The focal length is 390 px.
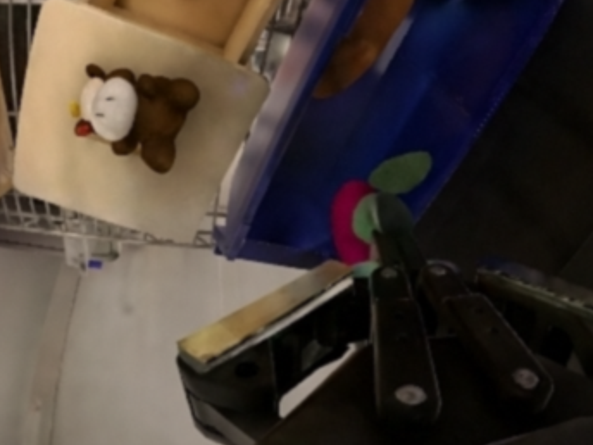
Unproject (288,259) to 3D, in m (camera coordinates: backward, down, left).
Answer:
(-0.380, 0.036, 0.008)

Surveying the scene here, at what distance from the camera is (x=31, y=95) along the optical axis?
0.199 metres

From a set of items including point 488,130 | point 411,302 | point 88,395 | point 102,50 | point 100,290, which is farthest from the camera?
point 100,290

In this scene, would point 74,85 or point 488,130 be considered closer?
point 74,85

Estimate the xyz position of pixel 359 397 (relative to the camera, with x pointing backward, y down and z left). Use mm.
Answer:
(-77, 37, -13)

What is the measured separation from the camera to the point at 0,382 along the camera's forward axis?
27.17 inches

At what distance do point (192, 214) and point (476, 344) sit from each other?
0.239 m

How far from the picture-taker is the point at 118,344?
2.843ft

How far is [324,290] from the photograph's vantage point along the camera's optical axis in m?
0.109

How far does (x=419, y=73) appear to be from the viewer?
299 millimetres

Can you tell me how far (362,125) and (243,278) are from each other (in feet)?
2.677

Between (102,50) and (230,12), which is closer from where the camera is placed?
(102,50)

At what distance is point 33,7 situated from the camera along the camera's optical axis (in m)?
0.507

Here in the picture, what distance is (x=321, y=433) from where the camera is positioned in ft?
0.225

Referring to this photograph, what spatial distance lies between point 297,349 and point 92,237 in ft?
1.315

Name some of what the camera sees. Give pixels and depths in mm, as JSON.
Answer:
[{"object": "brown toy", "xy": [130, 121], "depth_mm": 190}]

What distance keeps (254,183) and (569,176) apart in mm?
202

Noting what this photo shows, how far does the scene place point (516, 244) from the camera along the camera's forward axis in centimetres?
23.5
